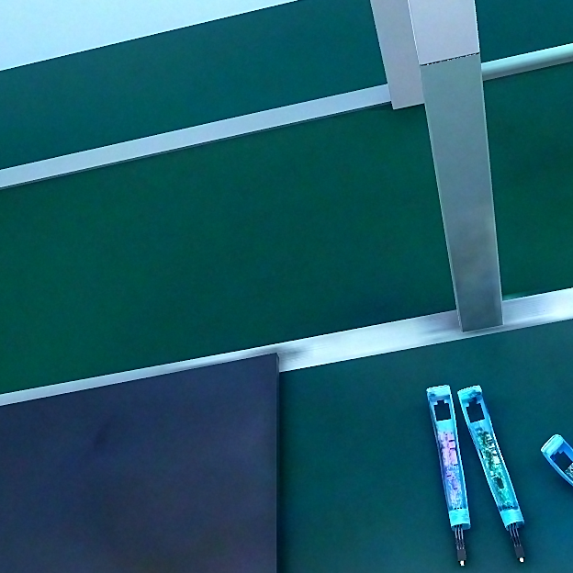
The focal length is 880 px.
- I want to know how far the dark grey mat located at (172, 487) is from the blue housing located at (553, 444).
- 17.1 inches
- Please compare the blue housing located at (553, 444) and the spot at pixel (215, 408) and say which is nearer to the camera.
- the blue housing located at (553, 444)
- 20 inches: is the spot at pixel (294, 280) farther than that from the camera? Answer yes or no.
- yes
